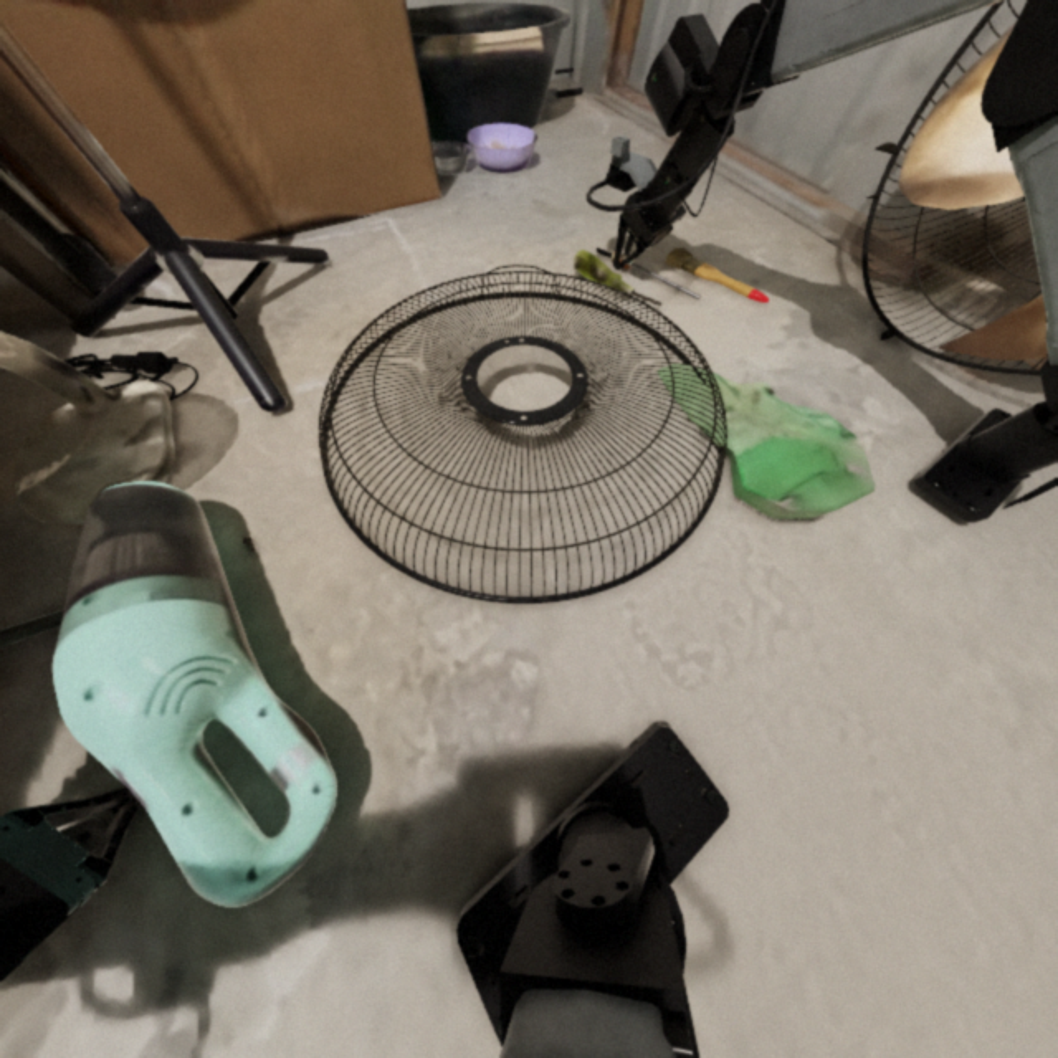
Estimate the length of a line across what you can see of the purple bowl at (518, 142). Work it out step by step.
Physical size ≈ 14.7 cm
Edge pixels: (471, 148), (533, 148)
Size in the image = 533 − 471 = 62 px
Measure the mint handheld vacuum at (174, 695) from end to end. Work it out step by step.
Physical size ≈ 30.8 cm
Edge pixels: (85, 520), (273, 890)
Size in the image = √((273 − 85)² + (890 − 520)²) = 415 px
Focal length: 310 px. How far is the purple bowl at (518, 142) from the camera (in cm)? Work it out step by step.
Depth = focal length × physical size ÷ size in the image = 310 × 14.7 ÷ 62 = 73.5 cm
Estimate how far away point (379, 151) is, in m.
0.585
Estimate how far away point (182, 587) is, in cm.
23.6
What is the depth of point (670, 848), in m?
0.218
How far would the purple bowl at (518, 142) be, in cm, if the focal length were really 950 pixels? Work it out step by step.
Depth = focal length × physical size ÷ size in the image = 950 × 14.7 ÷ 62 = 225.2 cm
